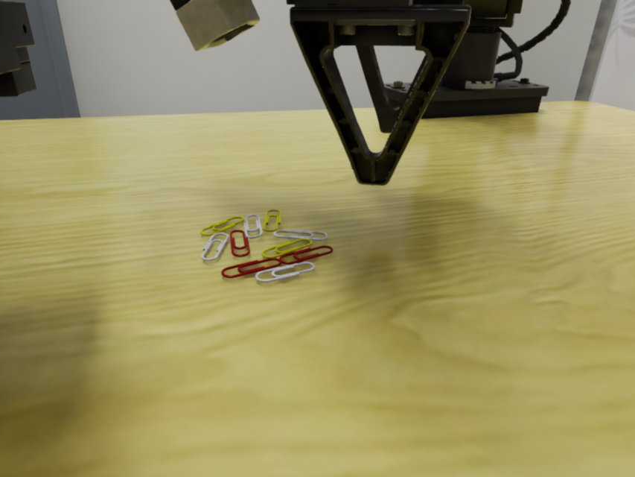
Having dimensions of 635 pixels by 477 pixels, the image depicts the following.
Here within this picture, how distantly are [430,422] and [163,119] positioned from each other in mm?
434

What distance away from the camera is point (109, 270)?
20.4 cm

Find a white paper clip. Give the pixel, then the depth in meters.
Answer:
[272,270], 0.204 meters

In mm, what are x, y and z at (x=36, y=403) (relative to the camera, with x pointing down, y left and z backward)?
(49, 84, -135)

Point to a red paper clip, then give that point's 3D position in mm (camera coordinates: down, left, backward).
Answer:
[223, 270], at (14, 42, -202)

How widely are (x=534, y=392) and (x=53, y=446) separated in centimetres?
14.2

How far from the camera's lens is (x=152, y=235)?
0.236 metres

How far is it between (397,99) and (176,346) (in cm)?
41.0

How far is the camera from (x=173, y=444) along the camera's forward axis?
4.87 inches

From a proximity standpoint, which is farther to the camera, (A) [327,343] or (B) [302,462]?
(A) [327,343]

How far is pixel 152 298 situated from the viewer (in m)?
0.185

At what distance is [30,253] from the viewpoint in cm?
21.6

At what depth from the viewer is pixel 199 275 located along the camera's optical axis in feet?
0.663

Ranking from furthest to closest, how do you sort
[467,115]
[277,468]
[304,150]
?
[467,115]
[304,150]
[277,468]

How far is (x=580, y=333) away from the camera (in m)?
0.173

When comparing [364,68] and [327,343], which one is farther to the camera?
[364,68]

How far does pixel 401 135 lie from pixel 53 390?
0.158 meters

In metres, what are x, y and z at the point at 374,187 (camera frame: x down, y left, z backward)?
(-0.035, -0.039, -0.309)

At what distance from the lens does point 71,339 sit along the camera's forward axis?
0.528 ft
